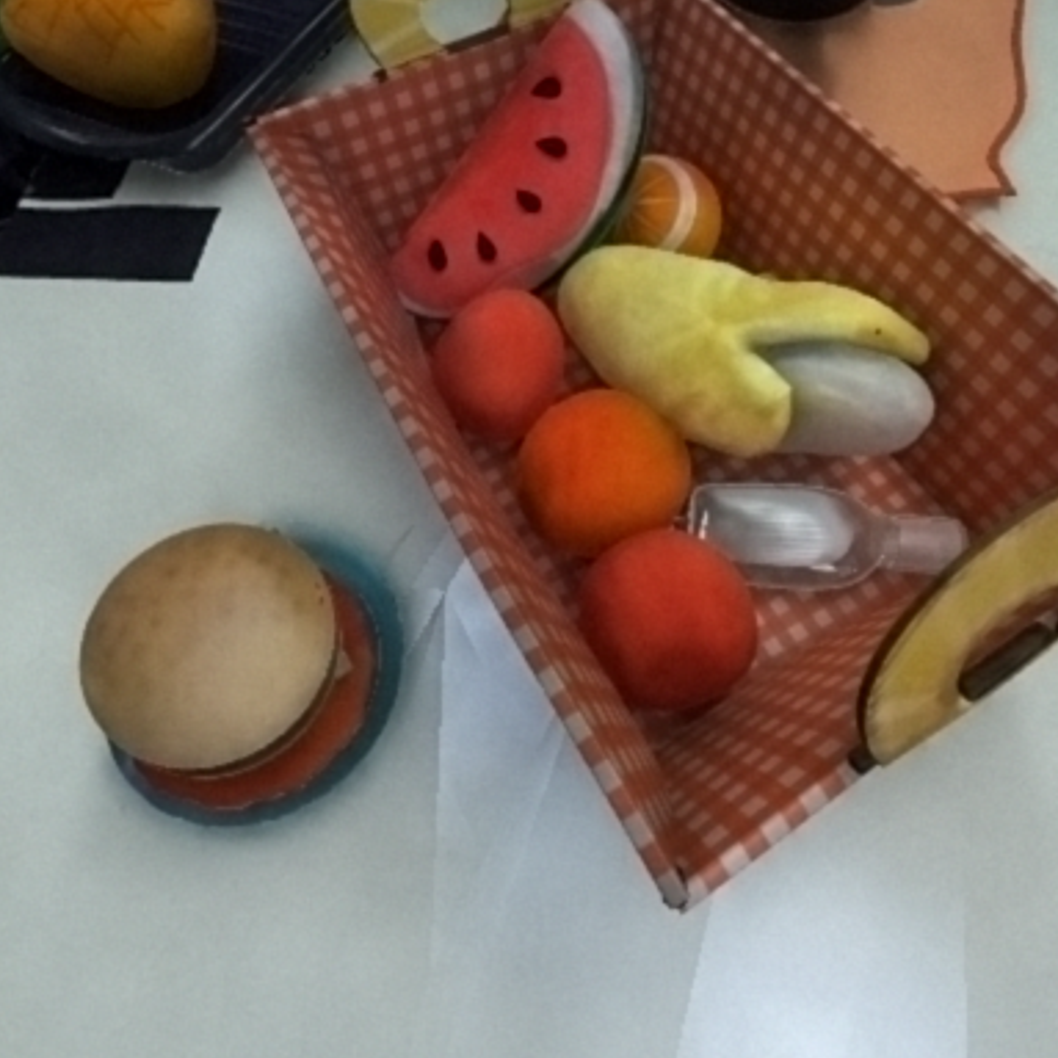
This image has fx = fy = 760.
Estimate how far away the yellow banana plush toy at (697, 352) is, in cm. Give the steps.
Real size ~ 12.5 cm
Opposite edges: (563, 326), (933, 400)
Size in the image = sqrt((933 - 563)**2 + (400 - 326)**2) = 377 px
Distance = focal length * real size / size in the image = 760 * 12.5 / 377 = 25.2 cm
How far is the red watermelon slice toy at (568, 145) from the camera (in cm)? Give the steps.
Real size ~ 12.1 cm
Opposite edges: (443, 322), (636, 49)
Size in the image = sqrt((636 - 443)**2 + (322 - 49)**2) = 334 px
Distance = focal length * real size / size in the image = 760 * 12.1 / 334 = 27.5 cm
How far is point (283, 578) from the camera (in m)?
0.216
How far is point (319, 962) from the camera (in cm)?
22.4
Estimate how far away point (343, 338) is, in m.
0.339
